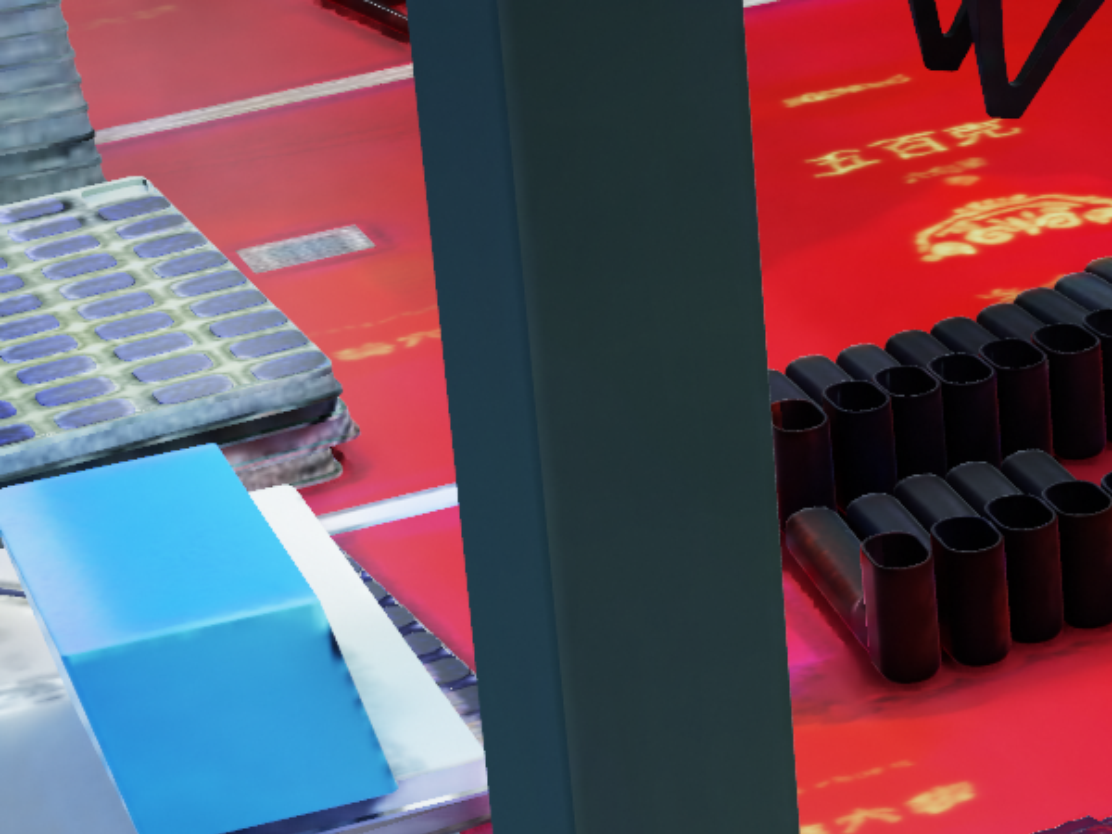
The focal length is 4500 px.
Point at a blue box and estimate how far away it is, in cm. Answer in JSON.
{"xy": [158, 543], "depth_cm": 154.6}
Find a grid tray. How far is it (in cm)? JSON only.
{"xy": [167, 325], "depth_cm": 188.4}
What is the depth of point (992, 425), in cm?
179.3
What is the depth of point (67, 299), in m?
1.918
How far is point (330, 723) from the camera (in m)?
1.529
